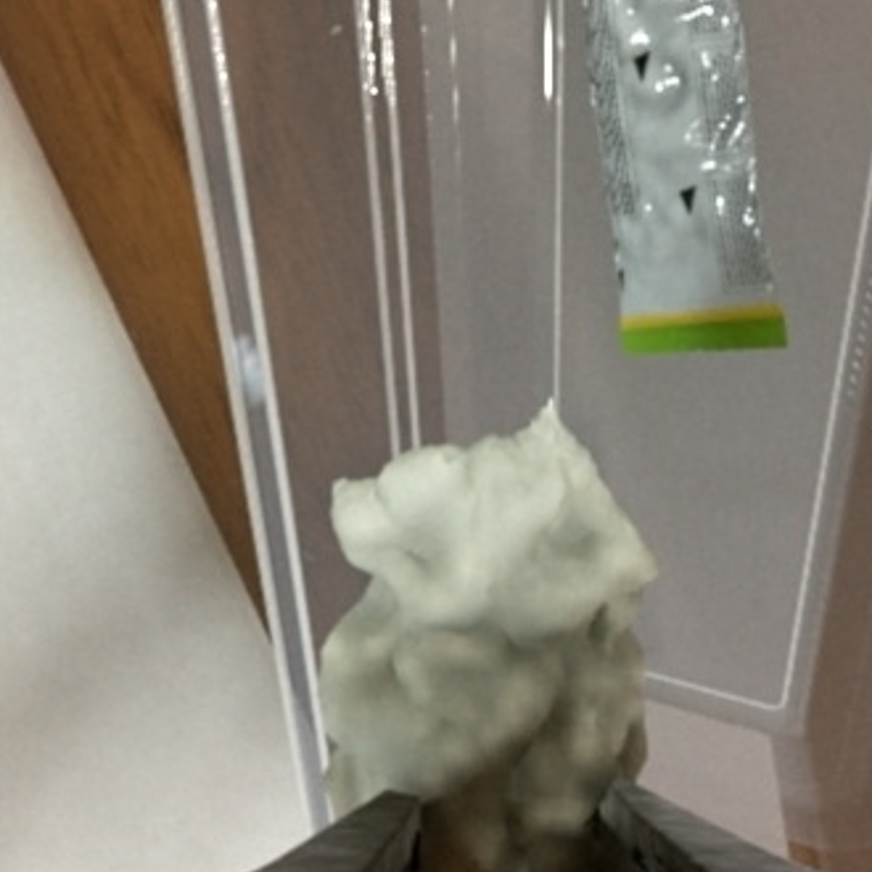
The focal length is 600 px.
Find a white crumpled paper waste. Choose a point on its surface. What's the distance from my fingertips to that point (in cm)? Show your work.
Where the fingertips would meet: at (515, 839), depth ≈ 6.6 cm
White crumpled paper waste: at (492, 617), depth ≈ 6.1 cm
Forward = object depth - fingertip depth = 6.1 - 6.6 = -0.5 cm
Right of the fingertips ≈ -0.3 cm
Down from the fingertips ≈ -2.7 cm
Straight-line distance = √(forward² + right² + down²) = √((-0.5)² + (-0.3)² + (-2.7)²) = 2.8 cm
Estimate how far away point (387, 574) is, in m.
0.064
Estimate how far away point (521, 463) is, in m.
0.065
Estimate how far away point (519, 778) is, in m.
0.060
